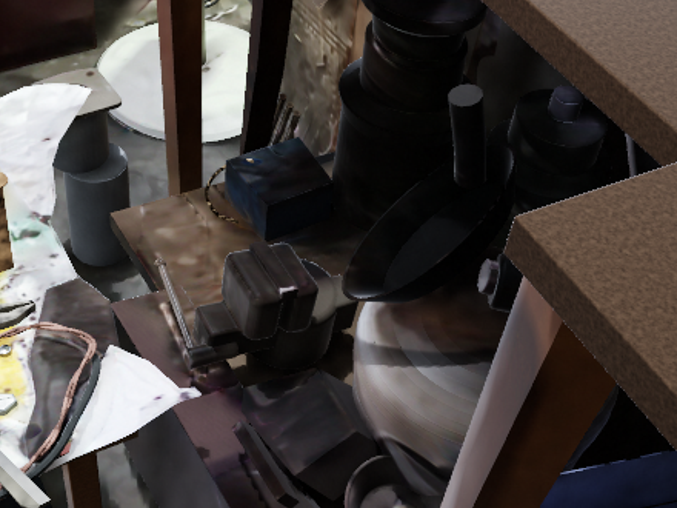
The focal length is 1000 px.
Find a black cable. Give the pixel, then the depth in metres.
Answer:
(70,427), 1.060 metres

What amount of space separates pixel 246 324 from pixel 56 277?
25.7 cm

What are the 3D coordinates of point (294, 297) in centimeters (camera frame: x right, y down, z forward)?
(-5.1, 5.1, 115.7)

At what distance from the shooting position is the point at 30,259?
125.0 cm

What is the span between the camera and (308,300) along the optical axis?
1.17m

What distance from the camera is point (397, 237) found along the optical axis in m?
1.17

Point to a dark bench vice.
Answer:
(256,284)

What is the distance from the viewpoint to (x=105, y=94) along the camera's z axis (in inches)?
60.45

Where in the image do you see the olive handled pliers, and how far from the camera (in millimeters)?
(3,316), 1167 millimeters

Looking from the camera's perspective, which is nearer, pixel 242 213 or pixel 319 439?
pixel 319 439

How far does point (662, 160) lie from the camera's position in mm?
762

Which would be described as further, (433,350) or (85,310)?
(85,310)

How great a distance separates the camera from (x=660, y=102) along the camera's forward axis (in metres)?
0.76

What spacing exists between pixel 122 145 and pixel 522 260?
1.42 metres

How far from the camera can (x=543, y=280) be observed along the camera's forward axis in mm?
647

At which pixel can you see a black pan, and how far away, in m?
(386, 273), 1.158 m

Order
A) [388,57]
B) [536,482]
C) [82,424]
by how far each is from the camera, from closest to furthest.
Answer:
1. [536,482]
2. [82,424]
3. [388,57]

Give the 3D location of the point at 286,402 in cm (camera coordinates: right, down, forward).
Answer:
(-6.1, 17.5, 118.5)

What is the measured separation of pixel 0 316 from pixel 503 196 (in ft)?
1.95

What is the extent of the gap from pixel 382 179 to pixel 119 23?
3.541 feet

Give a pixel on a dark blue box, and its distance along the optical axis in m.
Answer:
(279,210), 1.414 m

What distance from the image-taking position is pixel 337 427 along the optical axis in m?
1.16
